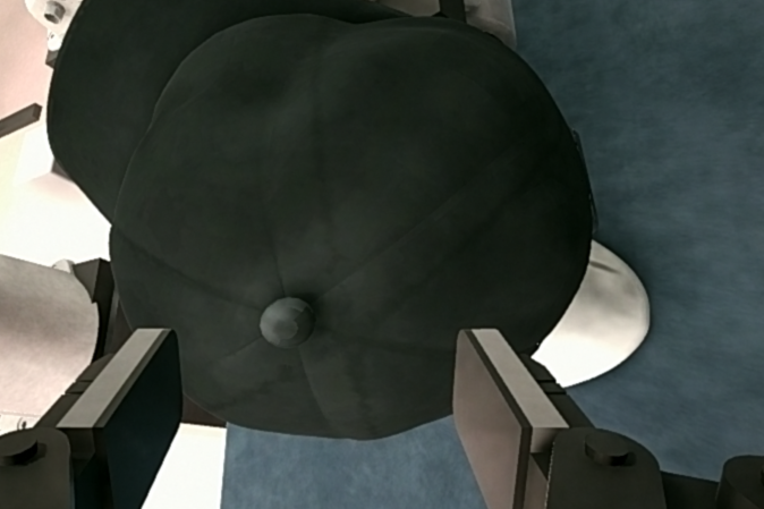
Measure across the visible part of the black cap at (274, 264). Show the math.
Actual span ≈ 16.8 cm
Edges: (208, 412), (391, 8)
Span in the image = √((391 − 208)² + (412 − 8)²) = 444 px
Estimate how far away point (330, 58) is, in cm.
17.5
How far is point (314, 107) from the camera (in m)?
0.161
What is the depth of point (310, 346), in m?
0.170
